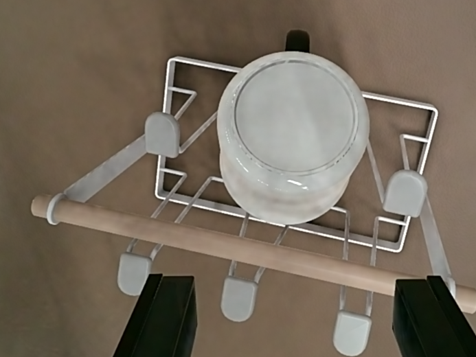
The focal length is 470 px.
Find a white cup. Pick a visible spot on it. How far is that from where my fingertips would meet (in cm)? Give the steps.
Where the fingertips would meet: at (293, 282), depth ≈ 17.1 cm
White cup: at (279, 167), depth ≈ 24.7 cm
Ahead = object depth - fingertip depth = 24.7 - 17.1 = 7.6 cm
Right of the fingertips ≈ -0.5 cm
Down from the fingertips ≈ -3.5 cm
Distance = sqrt(ahead^2 + right^2 + down^2) = sqrt(7.6^2 + (-0.5)^2 + (-3.5)^2) = 8.4 cm
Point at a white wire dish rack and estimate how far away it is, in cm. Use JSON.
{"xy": [348, 328], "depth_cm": 27.3}
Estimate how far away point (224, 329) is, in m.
0.476
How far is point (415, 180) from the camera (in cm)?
24.0
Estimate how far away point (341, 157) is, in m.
0.248
